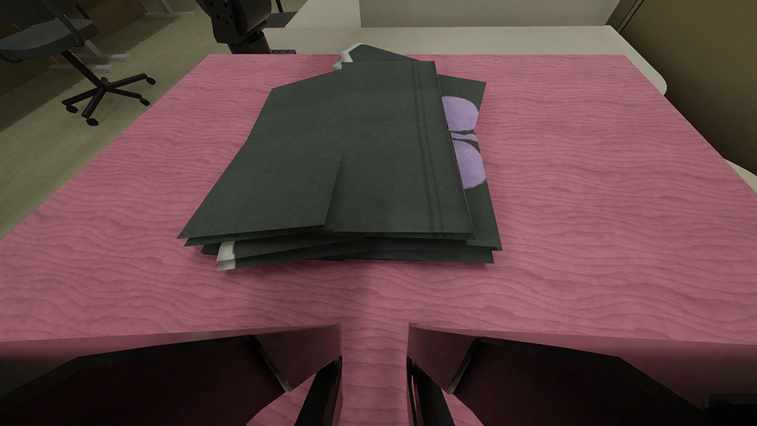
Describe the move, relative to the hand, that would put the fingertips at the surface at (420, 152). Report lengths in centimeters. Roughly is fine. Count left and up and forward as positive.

[-3, 8, 5]

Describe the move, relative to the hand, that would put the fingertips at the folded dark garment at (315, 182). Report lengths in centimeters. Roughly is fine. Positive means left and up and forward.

[3, 6, 3]

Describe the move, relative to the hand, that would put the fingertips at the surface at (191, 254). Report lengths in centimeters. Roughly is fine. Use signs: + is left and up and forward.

[11, 2, 5]

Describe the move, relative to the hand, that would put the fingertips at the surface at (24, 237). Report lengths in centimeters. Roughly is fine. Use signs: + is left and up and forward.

[23, 3, 6]

